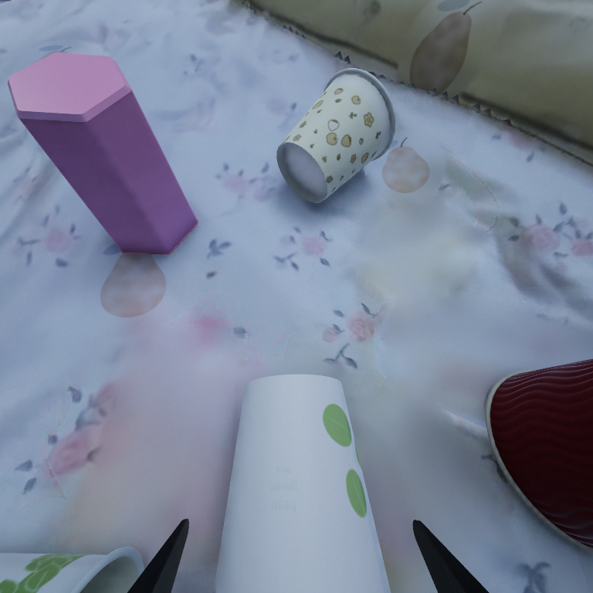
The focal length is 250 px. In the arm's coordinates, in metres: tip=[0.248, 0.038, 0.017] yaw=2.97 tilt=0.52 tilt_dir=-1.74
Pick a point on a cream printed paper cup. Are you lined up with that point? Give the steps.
Cream printed paper cup: pixel (314, 153)
Spot straight below the gripper: (295, 486)
Error right in the picture: about 0.015 m
Error up in the picture: about 0.196 m
Picture right, in the arm's axes = (cos(yaw), sin(yaw)) = (cos(2.97), sin(2.97)) = (-0.985, 0.171)
Picture up, in the arm's axes = (-sin(yaw), cos(yaw)) = (-0.171, -0.985)
Move = error right * picture right + error up * picture up = 0.015 * (-0.985, 0.171) + 0.196 * (-0.171, -0.985) = (-0.048, -0.190) m
Target = tip + move = (0.248, 0.038) + (-0.048, -0.190) = (0.200, -0.152) m
Distance to move = sqrt((-0.048)^2 + (-0.190)^2) = 0.196 m
Lined up (within 0.02 m)? 0.196 >= 0.02, so no
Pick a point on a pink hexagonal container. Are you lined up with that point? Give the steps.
Pink hexagonal container: pixel (115, 188)
Spot straight below the gripper: (295, 486)
Error right in the picture: about -0.101 m
Error up in the picture: about 0.149 m
Picture right, in the arm's axes = (cos(yaw), sin(yaw)) = (cos(2.97), sin(2.97)) = (-0.985, 0.171)
Picture up, in the arm's axes = (-sin(yaw), cos(yaw)) = (-0.171, -0.985)
Move = error right * picture right + error up * picture up = -0.101 * (-0.985, 0.171) + 0.149 * (-0.171, -0.985) = (0.074, -0.164) m
Target = tip + move = (0.248, 0.038) + (0.074, -0.164) = (0.322, -0.126) m
Distance to move = sqrt(0.074^2 + (-0.164)^2) = 0.180 m
Lined up (within 0.02 m)? 0.180 >= 0.02, so no
